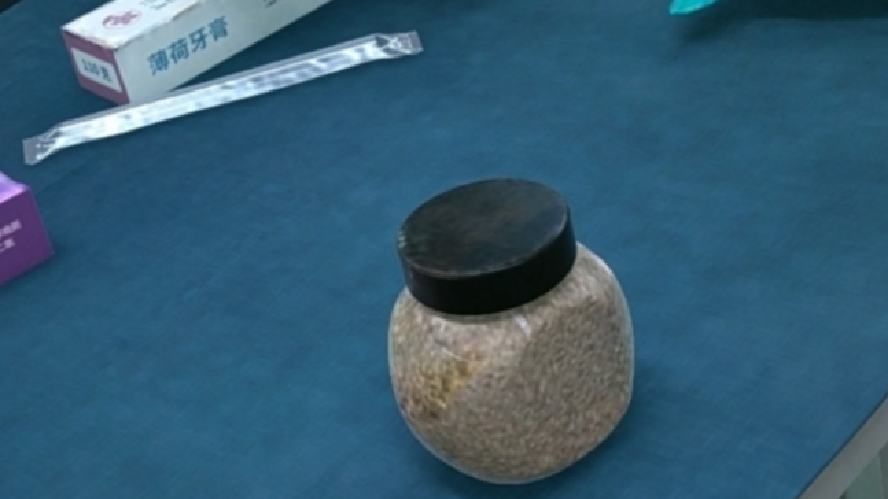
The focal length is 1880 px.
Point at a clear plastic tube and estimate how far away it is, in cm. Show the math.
Pixel: (316, 65)
Edges: (23, 150), (418, 36)
Apparent span = sqrt((418 - 23)^2 + (150 - 36)^2) = 411 px
True span: about 23.0 cm
Depth = focal length * true span / apparent span = 1880 * 23.0 / 411 = 105.2 cm
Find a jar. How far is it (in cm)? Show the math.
Pixel: (577, 353)
Edges: (397, 402), (633, 340)
Apparent span = sqrt((633 - 397)^2 + (402 - 340)^2) = 244 px
True span: about 9.3 cm
Depth = focal length * true span / apparent span = 1880 * 9.3 / 244 = 71.7 cm
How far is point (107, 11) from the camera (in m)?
1.095
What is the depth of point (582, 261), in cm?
70.0
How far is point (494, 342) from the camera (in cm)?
67.7
